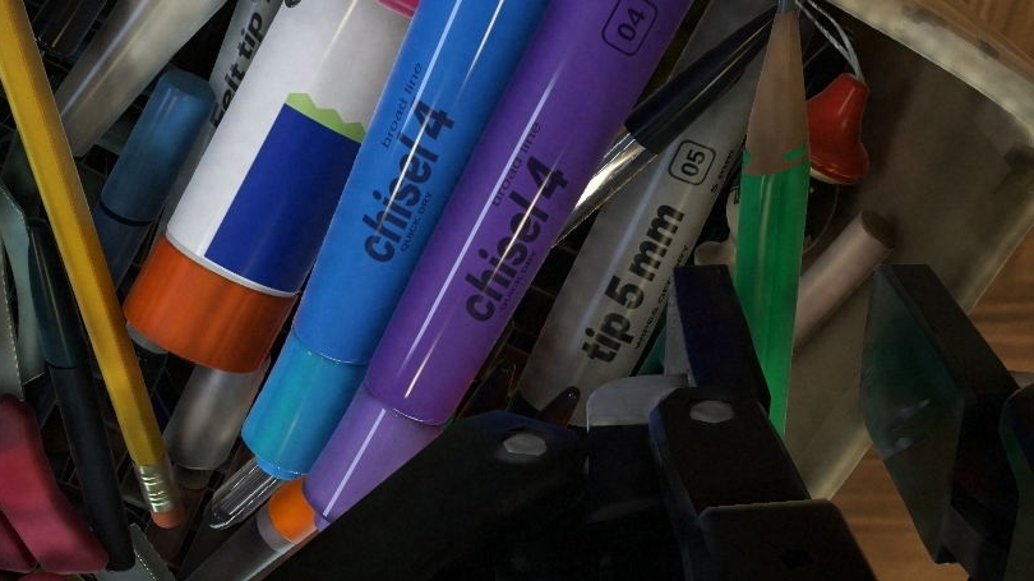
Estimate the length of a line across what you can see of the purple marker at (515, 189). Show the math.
Physical size: about 1.8 cm
Edges: (468, 162), (567, 219)
Size in pixels = sqrt((567 - 468)^2 + (219 - 162)^2) = 114 px
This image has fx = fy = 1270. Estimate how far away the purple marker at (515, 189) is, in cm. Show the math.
Distance = focal length * physical size / size in pixels = 1270 * 1.8 / 114 = 20.1 cm
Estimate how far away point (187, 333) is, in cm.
22.5
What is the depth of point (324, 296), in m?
0.20
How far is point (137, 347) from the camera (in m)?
0.25
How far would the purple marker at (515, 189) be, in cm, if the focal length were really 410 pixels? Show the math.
Distance = focal length * physical size / size in pixels = 410 * 1.8 / 114 = 6.5 cm
